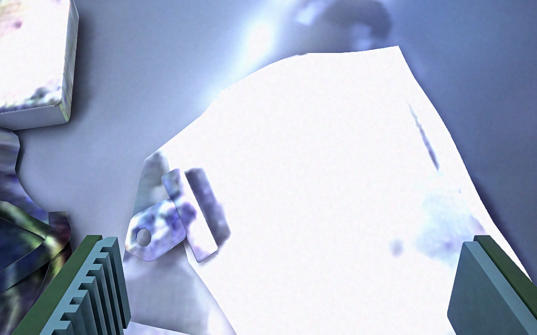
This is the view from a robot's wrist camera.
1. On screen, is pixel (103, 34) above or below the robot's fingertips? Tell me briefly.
Pixel (103, 34) appears above the robot's fingertips in the picture.
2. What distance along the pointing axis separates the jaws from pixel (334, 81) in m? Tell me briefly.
Roughly 0.254 metres ahead of the tips.
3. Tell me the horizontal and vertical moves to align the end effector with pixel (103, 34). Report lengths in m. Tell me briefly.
About 0.143 metres left and 0.014 metres up.
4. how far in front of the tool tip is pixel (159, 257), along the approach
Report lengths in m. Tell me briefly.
That'd be 0.160 metres.
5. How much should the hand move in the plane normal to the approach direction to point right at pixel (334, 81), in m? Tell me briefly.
You'd move 0.047 metres right and 0.015 metres down.
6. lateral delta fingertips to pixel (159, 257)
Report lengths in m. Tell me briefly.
From here, 0.078 metres left.
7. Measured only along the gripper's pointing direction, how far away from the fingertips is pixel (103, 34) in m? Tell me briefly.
That'd be 0.299 metres.
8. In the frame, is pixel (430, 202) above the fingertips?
Yes.
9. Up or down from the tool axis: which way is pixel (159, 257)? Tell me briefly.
It's down.
